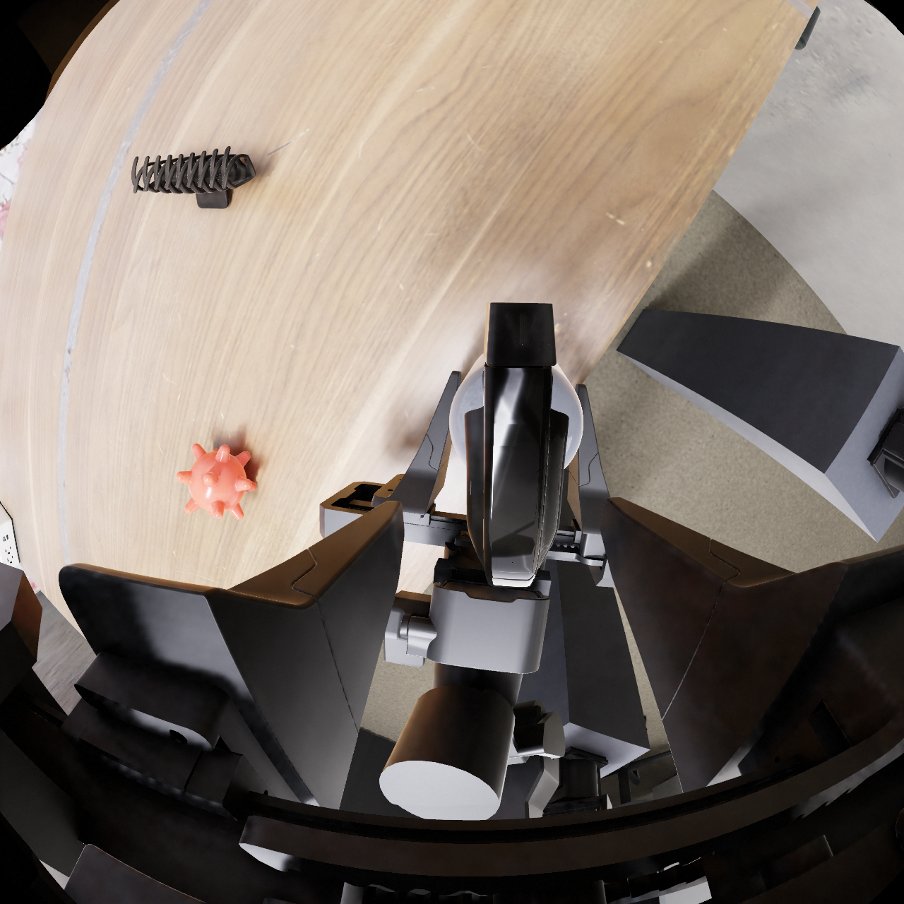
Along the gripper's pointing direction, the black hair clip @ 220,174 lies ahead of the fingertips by 19.3 cm.
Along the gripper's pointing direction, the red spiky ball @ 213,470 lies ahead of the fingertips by 16.3 cm.
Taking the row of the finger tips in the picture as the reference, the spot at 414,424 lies above it.
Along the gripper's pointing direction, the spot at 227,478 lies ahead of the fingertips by 16.6 cm.
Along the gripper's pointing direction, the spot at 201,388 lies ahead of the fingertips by 21.1 cm.
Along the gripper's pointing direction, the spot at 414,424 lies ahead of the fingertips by 18.9 cm.
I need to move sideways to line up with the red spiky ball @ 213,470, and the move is 20.2 cm to the left.
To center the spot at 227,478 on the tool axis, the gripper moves 19.3 cm to the left and 6.8 cm down.
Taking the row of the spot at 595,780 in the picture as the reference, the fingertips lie above it.
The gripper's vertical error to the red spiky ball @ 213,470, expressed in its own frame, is 6.1 cm down.
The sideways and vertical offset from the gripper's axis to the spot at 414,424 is 4.7 cm to the left and 3.3 cm down.
